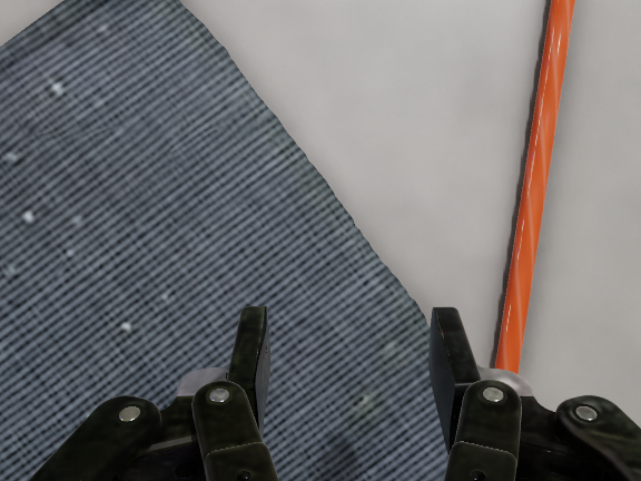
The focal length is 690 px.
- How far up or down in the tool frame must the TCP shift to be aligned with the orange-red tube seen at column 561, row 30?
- It's 7 centimeters up.
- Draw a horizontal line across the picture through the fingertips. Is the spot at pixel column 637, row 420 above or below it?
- The spot at pixel column 637, row 420 appears below the fingertips in the picture.
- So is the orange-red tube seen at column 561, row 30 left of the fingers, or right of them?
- Confirmed: right.
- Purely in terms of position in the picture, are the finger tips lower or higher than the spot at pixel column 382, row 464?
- The finger tips are higher in the picture.
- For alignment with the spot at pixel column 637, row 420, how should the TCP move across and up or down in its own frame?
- Shift 11 centimeters right and 7 centimeters down.
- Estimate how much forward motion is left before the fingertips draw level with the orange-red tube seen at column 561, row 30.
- Approx. 9 centimeters.
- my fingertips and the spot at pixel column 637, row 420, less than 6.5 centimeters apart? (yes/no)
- No
